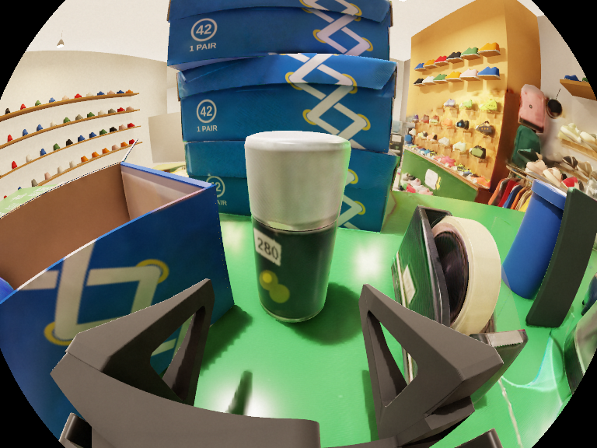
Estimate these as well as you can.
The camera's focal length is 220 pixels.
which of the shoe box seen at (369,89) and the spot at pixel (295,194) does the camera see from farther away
The shoe box seen at (369,89) lies farther out.
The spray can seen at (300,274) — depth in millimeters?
153 mm or so.
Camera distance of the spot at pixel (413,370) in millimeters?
Depth: 121 mm.
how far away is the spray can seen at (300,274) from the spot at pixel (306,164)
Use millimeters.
About 77 mm, straight-line.
